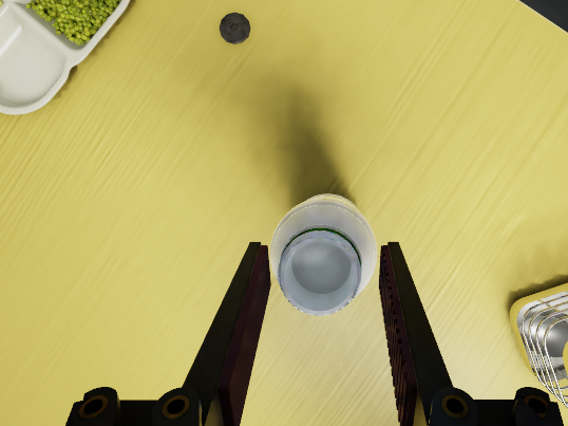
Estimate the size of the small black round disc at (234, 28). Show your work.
Actual size ~ 2.7 cm
Opposite edges: (223, 17), (245, 39)
Apparent size = sqrt((245 - 223)**2 + (39 - 17)**2) = 31 px
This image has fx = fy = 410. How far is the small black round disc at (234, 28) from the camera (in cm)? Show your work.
Distance = focal length * actual size / apparent size = 410 * 2.7 / 31 = 35.7 cm
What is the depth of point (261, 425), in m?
0.36
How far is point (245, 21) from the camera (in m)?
0.35
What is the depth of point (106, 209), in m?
0.36
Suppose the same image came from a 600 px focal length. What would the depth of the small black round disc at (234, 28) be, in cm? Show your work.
Distance = focal length * actual size / apparent size = 600 * 2.7 / 31 = 52.3 cm
